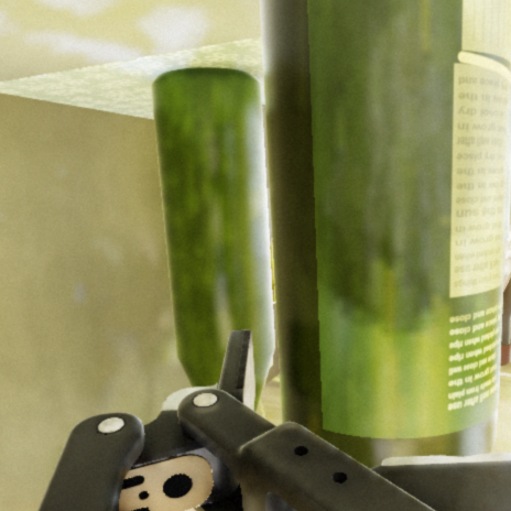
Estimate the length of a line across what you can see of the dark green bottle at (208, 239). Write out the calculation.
True size ~ 5.7 cm
Edge pixels: (165, 242), (269, 237)
Apparent size = sqrt((269 - 165)**2 + (242 - 237)**2) = 104 px
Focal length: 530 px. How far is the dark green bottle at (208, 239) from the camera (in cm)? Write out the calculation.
Depth = focal length * true size / apparent size = 530 * 5.7 / 104 = 29.0 cm
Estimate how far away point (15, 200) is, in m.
0.304
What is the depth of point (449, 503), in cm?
8.6
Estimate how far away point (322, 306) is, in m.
0.134
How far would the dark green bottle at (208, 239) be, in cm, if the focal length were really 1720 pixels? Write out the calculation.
Depth = focal length * true size / apparent size = 1720 * 5.7 / 104 = 94.3 cm
